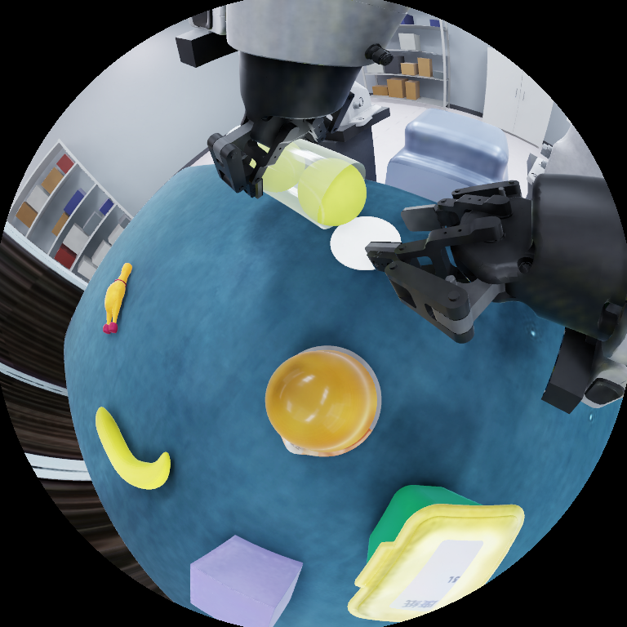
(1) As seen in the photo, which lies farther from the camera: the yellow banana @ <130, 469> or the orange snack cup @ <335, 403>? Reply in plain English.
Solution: Of the yellow banana @ <130, 469> and the orange snack cup @ <335, 403>, the one farther from the camera is the yellow banana.
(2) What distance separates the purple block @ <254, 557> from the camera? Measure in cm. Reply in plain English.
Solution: Along the camera's viewing axis, the purple block @ <254, 557> is 9.8 centimeters out.
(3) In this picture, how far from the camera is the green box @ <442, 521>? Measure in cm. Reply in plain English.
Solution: In this image, the depth of the green box @ <442, 521> is roughly 5.2 centimeters.
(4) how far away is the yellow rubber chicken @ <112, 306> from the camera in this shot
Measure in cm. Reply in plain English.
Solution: In camera coordinates, the yellow rubber chicken @ <112, 306> has a depth of 27.4 centimeters.
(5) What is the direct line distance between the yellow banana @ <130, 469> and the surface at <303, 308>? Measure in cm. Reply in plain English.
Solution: The 3D distance between the yellow banana @ <130, 469> and the surface at <303, 308> comes to 26.8 centimeters.
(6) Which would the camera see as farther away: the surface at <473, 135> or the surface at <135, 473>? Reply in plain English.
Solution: Of the surface at <473, 135> and the surface at <135, 473>, the more distant from the viewpoint is the surface at <473, 135>.
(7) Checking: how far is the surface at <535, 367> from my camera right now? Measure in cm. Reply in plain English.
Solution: The surface at <535, 367> lies at roughly 12.1 centimeters from the camera.
